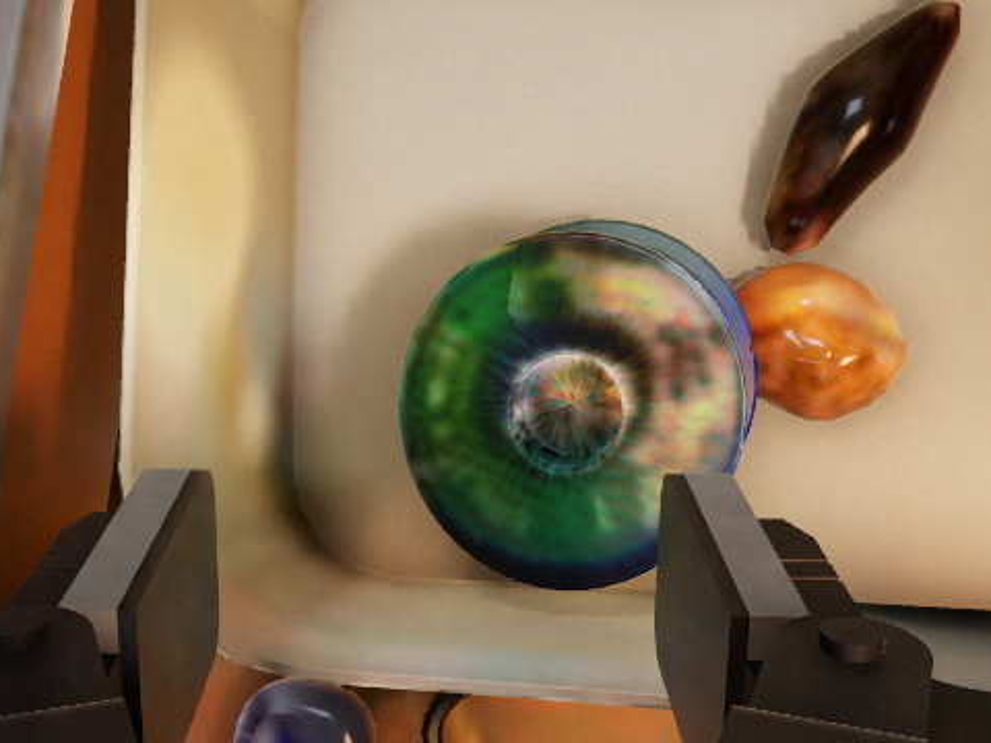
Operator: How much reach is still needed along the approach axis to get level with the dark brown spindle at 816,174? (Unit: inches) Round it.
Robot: 3 in or so.
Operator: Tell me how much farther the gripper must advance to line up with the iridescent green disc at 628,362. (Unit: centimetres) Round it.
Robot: Around 5 cm to go.
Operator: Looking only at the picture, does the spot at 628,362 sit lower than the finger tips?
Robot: No.
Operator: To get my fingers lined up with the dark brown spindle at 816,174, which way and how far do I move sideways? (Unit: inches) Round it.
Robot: Roughly 2 in right for the dark brown spindle at 816,174.
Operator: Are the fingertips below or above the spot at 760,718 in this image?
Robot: The fingertips appear above the spot at 760,718 in the image.
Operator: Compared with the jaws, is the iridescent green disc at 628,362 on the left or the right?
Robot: Right!
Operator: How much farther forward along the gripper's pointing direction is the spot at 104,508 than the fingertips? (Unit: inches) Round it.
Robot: 4 in in the pointing direction.
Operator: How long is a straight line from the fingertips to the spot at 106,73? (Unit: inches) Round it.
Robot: Around 4 in to the spot at 106,73.
